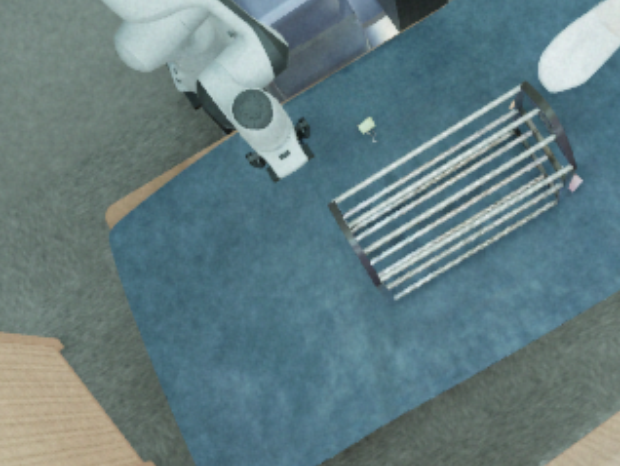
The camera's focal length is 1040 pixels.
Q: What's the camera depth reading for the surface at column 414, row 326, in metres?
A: Approximately 2.20 m.
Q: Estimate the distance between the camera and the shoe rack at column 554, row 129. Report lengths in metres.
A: Approximately 1.80 m.
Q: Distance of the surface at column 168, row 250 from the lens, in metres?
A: Approximately 2.30 m.
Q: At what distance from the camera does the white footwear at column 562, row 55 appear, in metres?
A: Approximately 2.03 m.
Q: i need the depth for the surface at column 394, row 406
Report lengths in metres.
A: Approximately 2.18 m.
